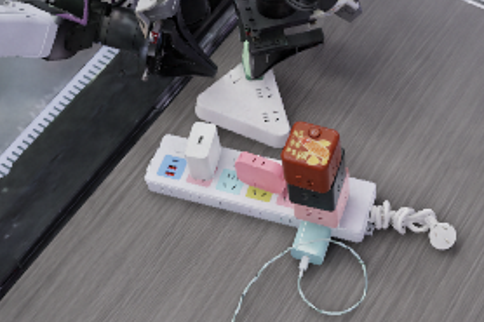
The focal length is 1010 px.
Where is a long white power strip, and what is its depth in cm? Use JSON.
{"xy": [168, 178], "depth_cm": 134.8}
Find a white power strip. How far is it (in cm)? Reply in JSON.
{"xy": [241, 98], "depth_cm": 140.7}
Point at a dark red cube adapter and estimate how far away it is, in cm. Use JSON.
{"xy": [317, 173], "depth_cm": 114.9}
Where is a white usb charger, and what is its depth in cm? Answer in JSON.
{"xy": [202, 150], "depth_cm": 130.5}
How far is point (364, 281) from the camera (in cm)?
128.2
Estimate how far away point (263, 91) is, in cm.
142.1
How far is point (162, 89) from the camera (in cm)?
147.1
